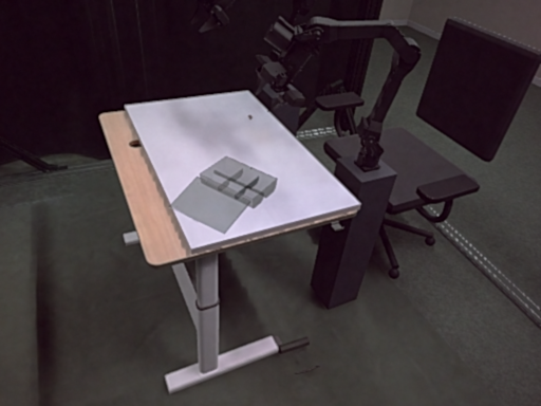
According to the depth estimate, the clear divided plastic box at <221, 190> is 112 cm from the camera.
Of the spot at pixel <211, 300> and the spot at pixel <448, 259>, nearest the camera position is the spot at pixel <211, 300>.
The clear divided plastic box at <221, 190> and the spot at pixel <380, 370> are 89 cm apart.
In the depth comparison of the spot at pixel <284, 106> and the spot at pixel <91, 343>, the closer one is the spot at pixel <91, 343>.
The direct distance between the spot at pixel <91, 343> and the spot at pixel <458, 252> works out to 163 cm.
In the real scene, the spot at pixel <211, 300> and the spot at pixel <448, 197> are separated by 83 cm, point to point.
